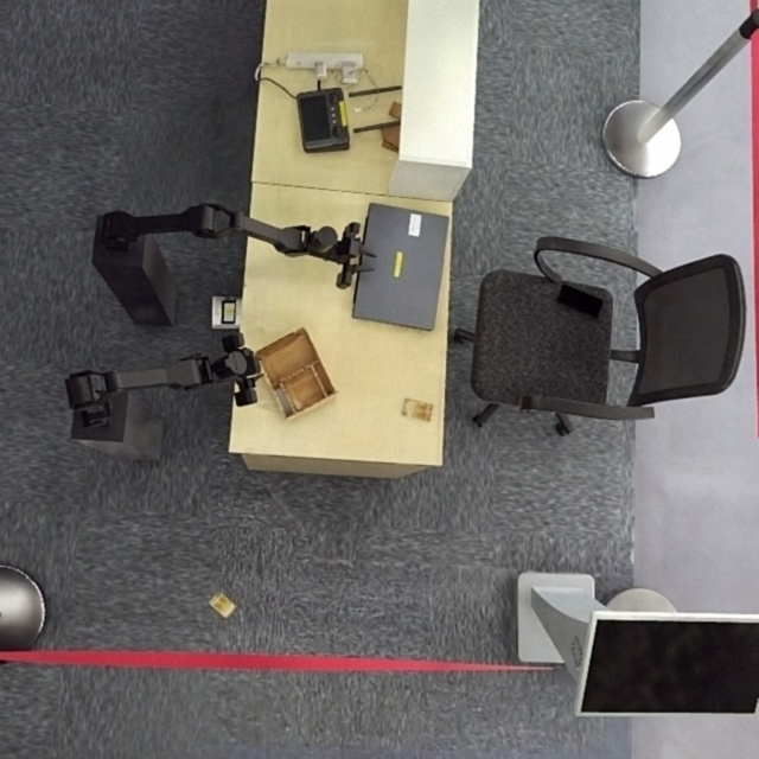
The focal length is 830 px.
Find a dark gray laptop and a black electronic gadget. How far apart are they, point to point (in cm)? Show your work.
Dark gray laptop: pixel (393, 292), depth ~ 242.9 cm
Black electronic gadget: pixel (323, 126), depth ~ 246.4 cm
Gap across the image ~ 53.7 cm
Depth gap = 246.4 - 242.9 = 3.5 cm
Total distance = sqrt(gap across the image**2 + depth gap**2) = sqrt(53.7**2 + 3.5**2) = 53.8 cm
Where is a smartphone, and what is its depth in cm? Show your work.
Position in the image: (566, 299)
Edge pixels: (559, 292), (601, 310)
Size in the image = sqrt((601 - 559)**2 + (310 - 292)**2) = 46 px
Real size ~ 15.4 cm
Distance from the camera = focal length * real size / size in the image = 830 * 15.4 / 46 = 277.9 cm
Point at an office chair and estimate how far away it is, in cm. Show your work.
Position in the image: (683, 308)
Edge pixels: (475, 327), (742, 354)
Size in the image = sqrt((742 - 475)**2 + (354 - 327)**2) = 268 px
Real size ~ 83.3 cm
Distance from the camera = focal length * real size / size in the image = 830 * 83.3 / 268 = 258.0 cm
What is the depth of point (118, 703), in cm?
286.4
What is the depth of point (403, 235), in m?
2.461
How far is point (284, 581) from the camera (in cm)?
300.1
